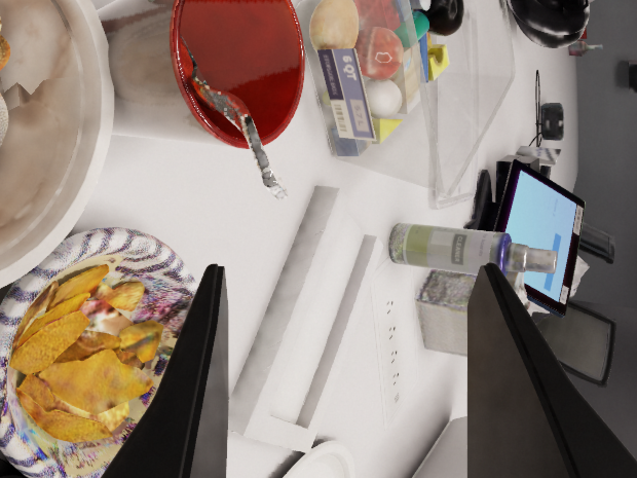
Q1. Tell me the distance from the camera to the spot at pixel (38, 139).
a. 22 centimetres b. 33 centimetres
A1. a

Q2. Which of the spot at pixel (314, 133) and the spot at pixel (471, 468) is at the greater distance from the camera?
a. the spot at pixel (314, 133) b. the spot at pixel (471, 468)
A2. a

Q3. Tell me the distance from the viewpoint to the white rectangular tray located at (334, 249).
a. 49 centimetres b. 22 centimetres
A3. a

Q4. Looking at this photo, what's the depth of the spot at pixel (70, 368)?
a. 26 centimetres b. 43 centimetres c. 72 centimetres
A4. a

